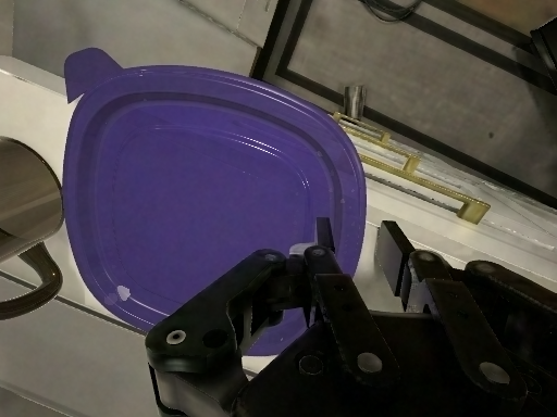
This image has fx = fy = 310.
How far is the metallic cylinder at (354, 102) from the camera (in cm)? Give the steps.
Physical span ~ 6.3 cm
Edge pixels: (343, 102), (364, 102)
Apparent span = 364 - 343 = 21 px
Depth = focal length * physical span / apparent span = 310 * 6.3 / 21 = 93.0 cm
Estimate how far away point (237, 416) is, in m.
0.064
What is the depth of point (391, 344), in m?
0.082
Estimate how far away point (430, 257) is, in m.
0.120
